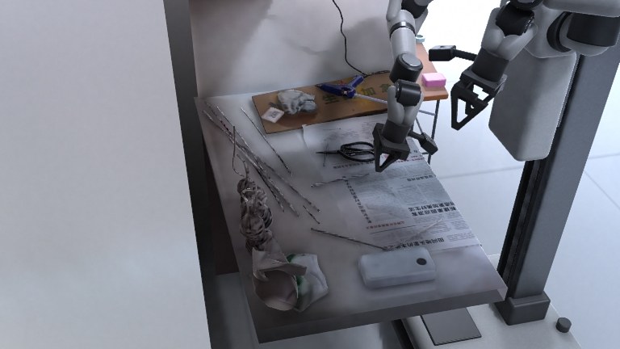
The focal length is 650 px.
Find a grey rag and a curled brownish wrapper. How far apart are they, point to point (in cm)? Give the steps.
Grey rag: at (290, 103), depth ≈ 182.9 cm
Curled brownish wrapper: at (282, 291), depth ≈ 123.3 cm
Offset in the image plane ≈ 42.0 cm
Depth offset = 182.9 - 123.3 = 59.6 cm
Straight-line distance = sqrt(offset in the image plane^2 + depth offset^2) = sqrt(42.0^2 + 59.6^2) = 72.9 cm
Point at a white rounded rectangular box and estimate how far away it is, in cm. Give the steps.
Position in the image: (418, 258)
Edges: (360, 272), (433, 262)
Size in pixels = sqrt((433 - 360)^2 + (272 - 262)^2) = 74 px
True size ≈ 15.3 cm
Depth = focal length * true size / size in pixels = 650 * 15.3 / 74 = 134.4 cm
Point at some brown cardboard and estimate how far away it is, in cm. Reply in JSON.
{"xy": [338, 109], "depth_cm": 184.2}
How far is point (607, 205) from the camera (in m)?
2.72
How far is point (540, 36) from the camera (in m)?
1.34
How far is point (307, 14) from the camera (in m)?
1.84
